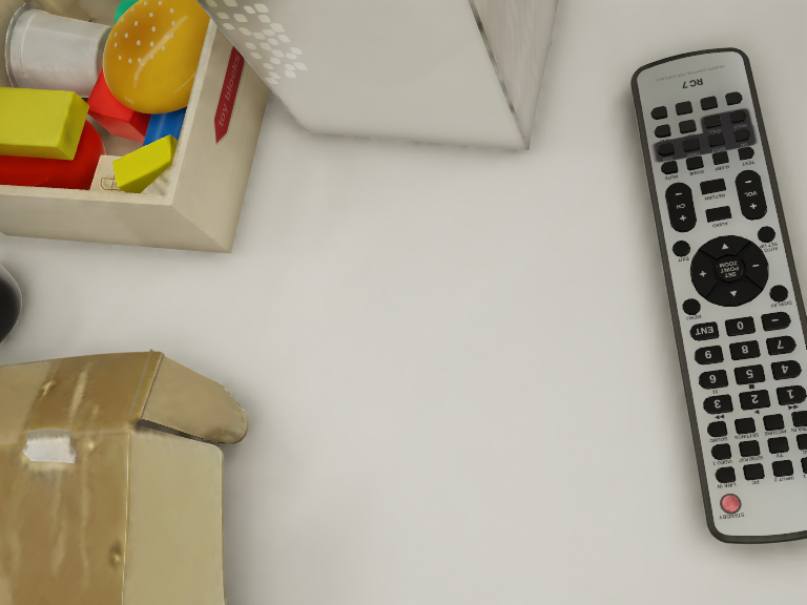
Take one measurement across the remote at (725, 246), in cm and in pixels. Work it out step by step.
Physical size ≈ 20.5 cm
Endpoints: (692, 51), (777, 543)
Apparent size = √((777 − 692)² + (543 − 51)²) = 499 px
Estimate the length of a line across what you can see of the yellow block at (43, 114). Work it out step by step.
Physical size ≈ 3.1 cm
Endpoints: (40, 157), (45, 89)
Apparent size = √((45 − 40)² + (157 − 89)²) = 68 px
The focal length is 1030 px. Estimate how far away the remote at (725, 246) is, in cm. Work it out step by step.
Distance = focal length × physical size ÷ apparent size = 1030 × 20.5 ÷ 499 = 42.3 cm
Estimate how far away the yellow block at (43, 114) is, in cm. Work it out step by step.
Distance = focal length × physical size ÷ apparent size = 1030 × 3.1 ÷ 68 = 47.0 cm
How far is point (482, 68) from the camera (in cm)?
40.1
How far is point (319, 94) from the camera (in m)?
0.457
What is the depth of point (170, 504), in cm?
40.6
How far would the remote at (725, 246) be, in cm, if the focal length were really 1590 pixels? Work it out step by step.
Distance = focal length × physical size ÷ apparent size = 1590 × 20.5 ÷ 499 = 65.3 cm
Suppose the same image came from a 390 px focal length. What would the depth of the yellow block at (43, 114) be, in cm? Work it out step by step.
Distance = focal length × physical size ÷ apparent size = 390 × 3.1 ÷ 68 = 17.8 cm
